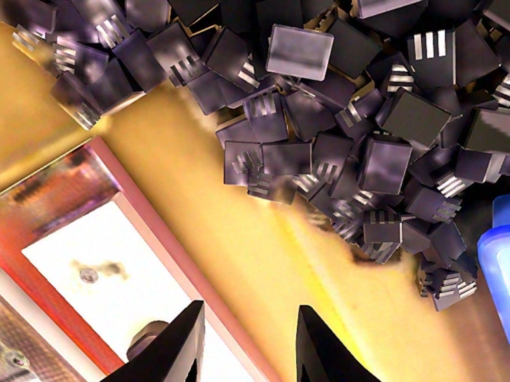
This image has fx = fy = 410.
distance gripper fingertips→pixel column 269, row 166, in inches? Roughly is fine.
Pixel column 269, row 166 is 2 inches away.

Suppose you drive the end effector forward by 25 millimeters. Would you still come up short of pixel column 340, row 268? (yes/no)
yes

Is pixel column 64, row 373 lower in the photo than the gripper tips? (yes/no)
Yes.

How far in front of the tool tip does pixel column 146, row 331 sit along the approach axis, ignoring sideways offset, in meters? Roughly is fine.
0.03 meters ahead.

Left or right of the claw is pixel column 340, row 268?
Pretty sure it's right.

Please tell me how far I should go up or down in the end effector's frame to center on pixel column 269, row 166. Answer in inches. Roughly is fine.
Move 1 inch up.

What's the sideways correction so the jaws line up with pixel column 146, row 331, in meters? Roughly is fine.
About 0.04 meters left.

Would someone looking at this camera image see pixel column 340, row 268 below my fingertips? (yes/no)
No.

